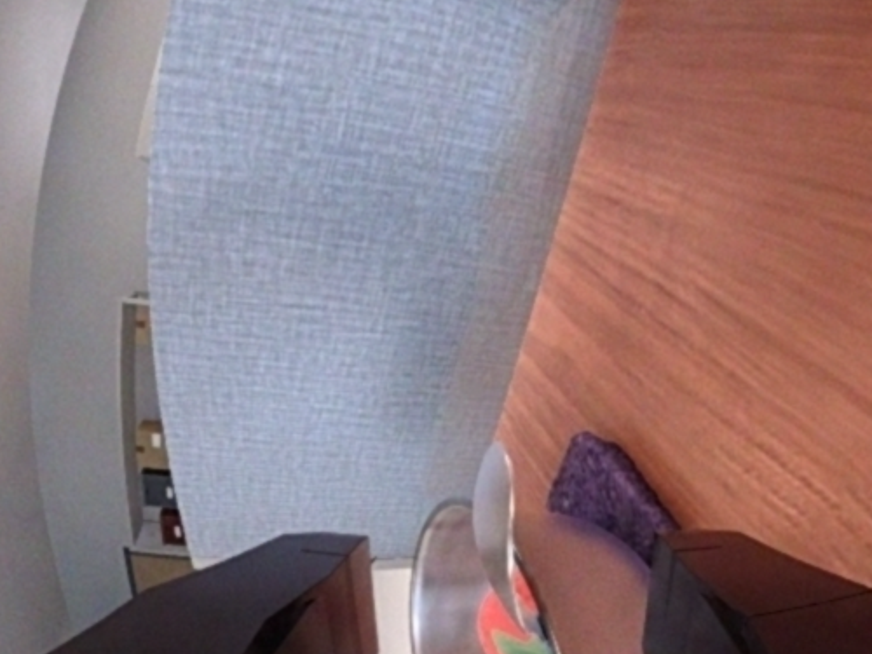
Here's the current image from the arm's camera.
forward distance from fingertips along the approach axis to the spoon near x=489, y=529: 17mm.
forward distance from fingertips along the approach axis to the surface at x=667, y=272: 100mm.
forward distance from fingertips along the approach axis to the surface at x=443, y=103: 186mm.
forward distance from fingertips along the approach axis to the surface at x=593, y=574: 46mm.
